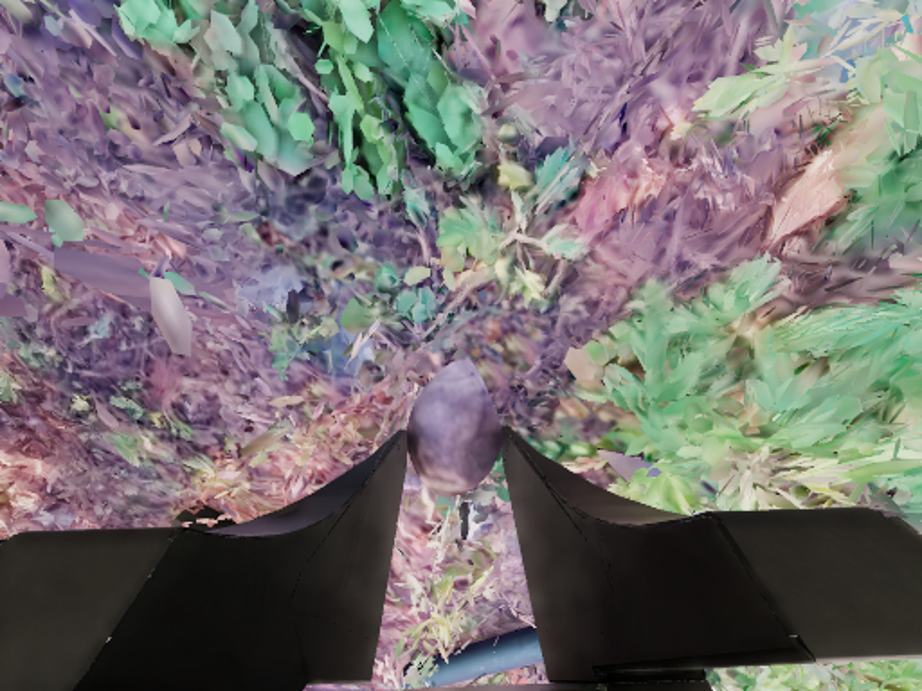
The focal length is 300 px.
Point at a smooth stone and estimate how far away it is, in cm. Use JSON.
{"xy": [456, 420], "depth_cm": 12.7}
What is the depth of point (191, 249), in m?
0.207
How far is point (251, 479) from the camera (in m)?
0.279
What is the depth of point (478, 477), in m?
0.134
